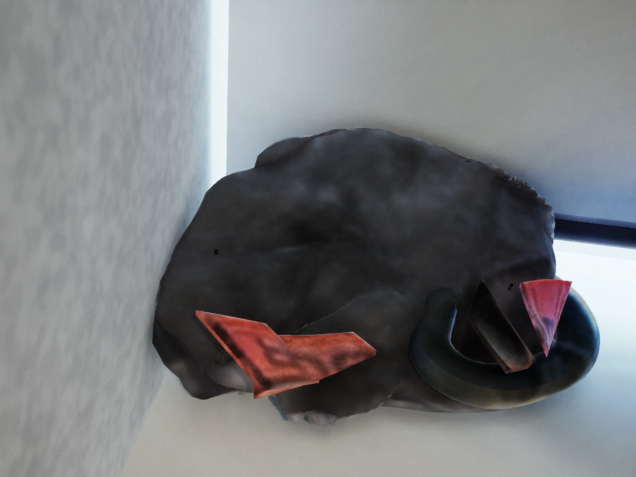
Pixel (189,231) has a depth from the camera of 36.9 cm.
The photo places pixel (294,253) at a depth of 37.7 cm.
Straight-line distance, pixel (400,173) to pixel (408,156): 1.3 cm.
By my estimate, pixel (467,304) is 38.7 cm from the camera.
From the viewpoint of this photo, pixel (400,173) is 41.1 cm away.
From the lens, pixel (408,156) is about 41.5 cm away.
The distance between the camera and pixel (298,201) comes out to 38.3 cm.
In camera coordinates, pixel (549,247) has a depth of 41.8 cm.
